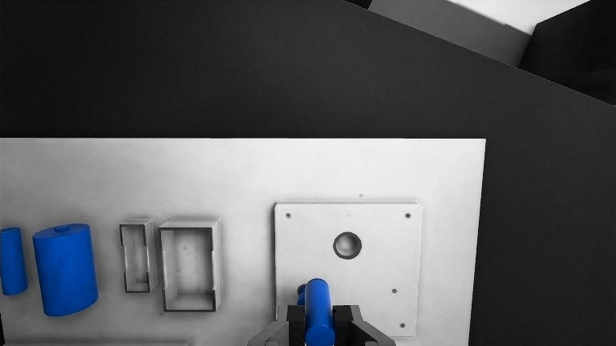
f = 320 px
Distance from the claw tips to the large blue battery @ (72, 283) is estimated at 18 cm.
